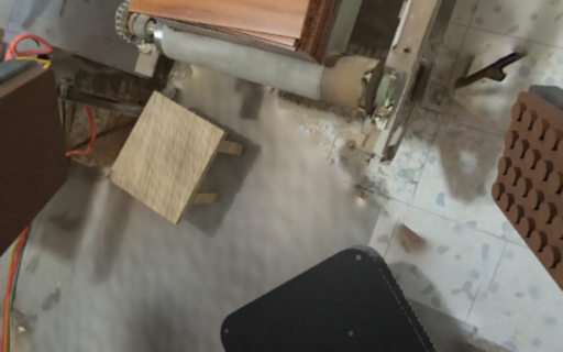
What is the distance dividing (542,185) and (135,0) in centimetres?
103.3

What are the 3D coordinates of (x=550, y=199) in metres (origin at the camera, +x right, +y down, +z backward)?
(0.038, 0.003, -0.073)

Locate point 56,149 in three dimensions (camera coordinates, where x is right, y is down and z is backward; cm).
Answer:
(-3.8, -0.5, -8.6)

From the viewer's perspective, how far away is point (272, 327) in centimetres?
135.3

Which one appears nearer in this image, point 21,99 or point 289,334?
point 21,99

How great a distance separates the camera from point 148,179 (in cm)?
163.1

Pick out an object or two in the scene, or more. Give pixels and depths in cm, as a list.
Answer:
- brown wood panel (276, 39): 89.5 cm
- small wooden stool (172, 184): 160.1 cm

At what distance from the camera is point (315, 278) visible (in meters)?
1.317

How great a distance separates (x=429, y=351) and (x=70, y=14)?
130.4 centimetres

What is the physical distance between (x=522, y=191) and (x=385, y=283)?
4.010ft

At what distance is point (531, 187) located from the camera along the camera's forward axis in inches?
3.09

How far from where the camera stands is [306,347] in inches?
51.93

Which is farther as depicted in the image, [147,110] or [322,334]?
[147,110]

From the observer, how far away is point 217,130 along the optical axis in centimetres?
155.3

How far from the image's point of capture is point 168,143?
1.610m

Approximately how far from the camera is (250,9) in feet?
2.973

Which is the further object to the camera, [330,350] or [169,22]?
[330,350]
